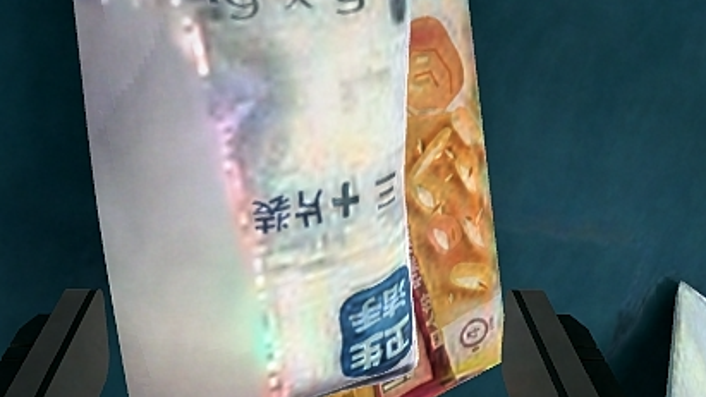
[request] Which direction and how far sideways to align the fingertips with point (143, 370)?
[reply] For point (143, 370): 0.043m left.
[request] Looking at the gripper, is point (507, 217) off to its left or its right?
[reply] Hmm, right.
[request] What distance along the pointing axis separates the jaws from point (507, 217)?
[reply] Still 0.130m.
